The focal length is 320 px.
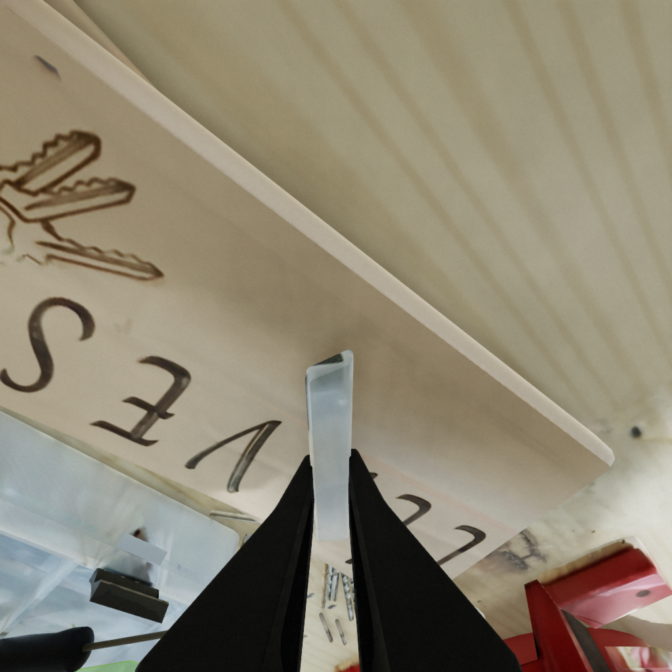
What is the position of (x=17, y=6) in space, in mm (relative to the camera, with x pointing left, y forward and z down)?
(77, 76, -79)

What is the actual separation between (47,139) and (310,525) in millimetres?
137

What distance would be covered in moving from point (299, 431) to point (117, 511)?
12.9 centimetres

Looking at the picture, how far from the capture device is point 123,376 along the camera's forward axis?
117 millimetres

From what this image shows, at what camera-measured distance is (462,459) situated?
0.141 metres

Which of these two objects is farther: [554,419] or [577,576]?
[577,576]

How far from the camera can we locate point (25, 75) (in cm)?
8.0

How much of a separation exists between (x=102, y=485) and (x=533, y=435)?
225mm

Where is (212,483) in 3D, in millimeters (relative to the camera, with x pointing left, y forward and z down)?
(55, 141, 66)

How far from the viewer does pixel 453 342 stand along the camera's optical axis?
0.389 feet

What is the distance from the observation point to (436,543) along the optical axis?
0.165 m

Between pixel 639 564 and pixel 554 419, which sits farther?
pixel 639 564

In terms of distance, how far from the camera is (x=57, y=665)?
6.44 inches

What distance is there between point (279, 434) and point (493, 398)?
0.289 ft

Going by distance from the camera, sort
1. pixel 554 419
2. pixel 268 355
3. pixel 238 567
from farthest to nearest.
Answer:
pixel 554 419 > pixel 268 355 > pixel 238 567

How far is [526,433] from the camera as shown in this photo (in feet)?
0.447

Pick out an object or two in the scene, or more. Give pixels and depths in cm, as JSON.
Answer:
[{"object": "translucent white strip", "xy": [331, 490], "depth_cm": 11.7}]

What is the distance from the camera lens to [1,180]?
89mm
